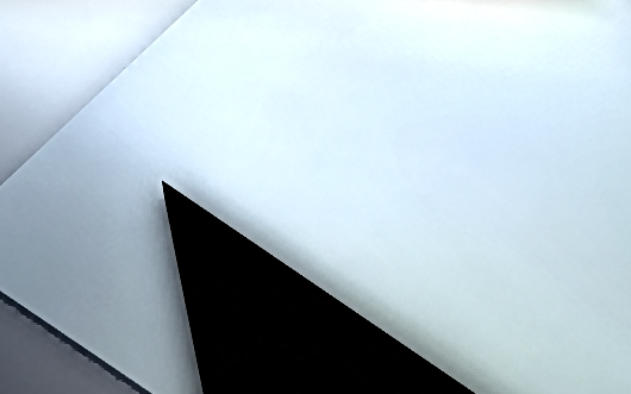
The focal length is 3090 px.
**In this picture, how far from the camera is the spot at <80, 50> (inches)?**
38.6 inches

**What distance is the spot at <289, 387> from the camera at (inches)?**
34.3 inches

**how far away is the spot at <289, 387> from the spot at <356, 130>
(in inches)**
4.2 inches

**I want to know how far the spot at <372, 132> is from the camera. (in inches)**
37.2 inches

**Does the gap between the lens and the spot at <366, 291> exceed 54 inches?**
Nope

